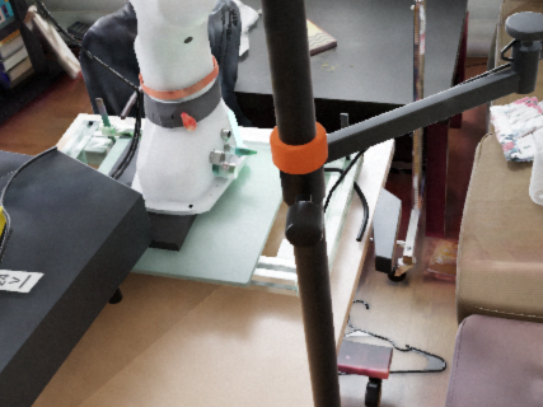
The clothes rack at 412,233 is how far from the camera?
a: 1252 centimetres
b: 203 centimetres
c: 372 centimetres
d: 682 centimetres

b: 203 centimetres

Estimate the camera's range to the hanger at 440,363.
a: 102 centimetres
b: 343 centimetres
c: 187 centimetres

c: 187 centimetres

Find the depth of pixel 224,341.
a: 306 centimetres
b: 109 centimetres
c: 183 centimetres

b: 109 centimetres

Looking at this photo, what's the depth of pixel 158,309?
a: 62 centimetres
b: 391 centimetres
c: 115 centimetres
d: 212 centimetres

c: 115 centimetres

How much distance separates the camera from pixel 416,366?
a: 187 centimetres
b: 360 centimetres

a: 187 centimetres

How far is pixel 307,76 from me, looking through this camera?
a: 38 centimetres
b: 96 centimetres
c: 61 centimetres

c: 61 centimetres

